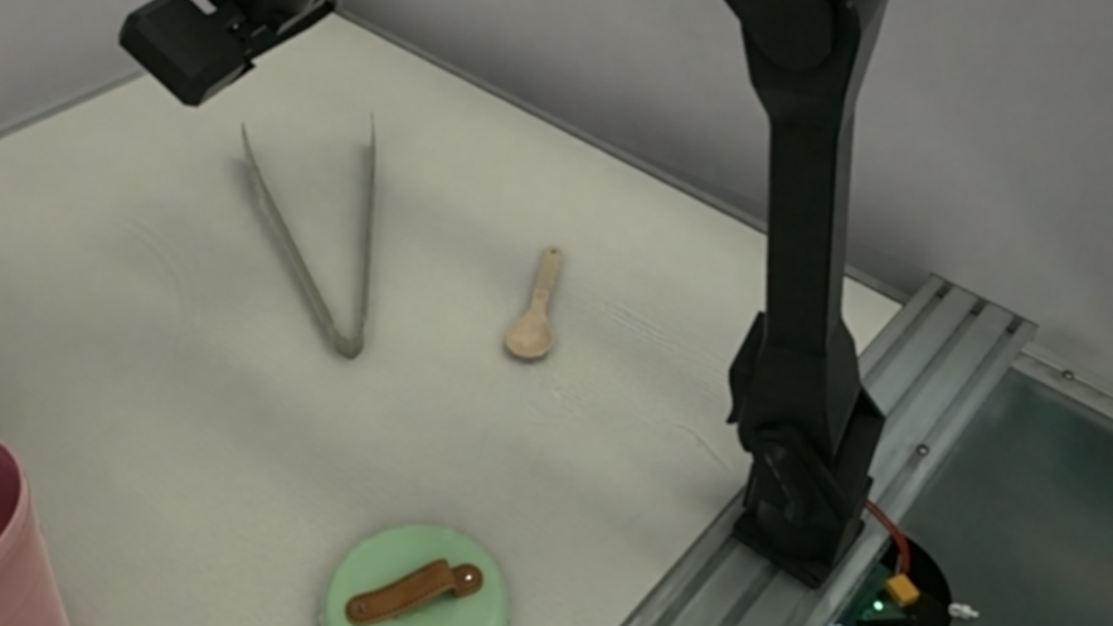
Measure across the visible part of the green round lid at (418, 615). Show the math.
Real size ≈ 11.0 cm
Opposite edges: (319, 615), (509, 615)
Apparent size = 509 - 319 = 190 px
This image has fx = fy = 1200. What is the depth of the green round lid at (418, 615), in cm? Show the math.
Depth = focal length × real size / apparent size = 1200 × 11.0 / 190 = 69.5 cm
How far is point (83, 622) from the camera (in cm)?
69.6
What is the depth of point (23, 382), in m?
0.842
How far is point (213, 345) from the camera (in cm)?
88.2
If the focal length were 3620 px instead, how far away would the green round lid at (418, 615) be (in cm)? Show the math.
Depth = focal length × real size / apparent size = 3620 × 11.0 / 190 = 209.6 cm
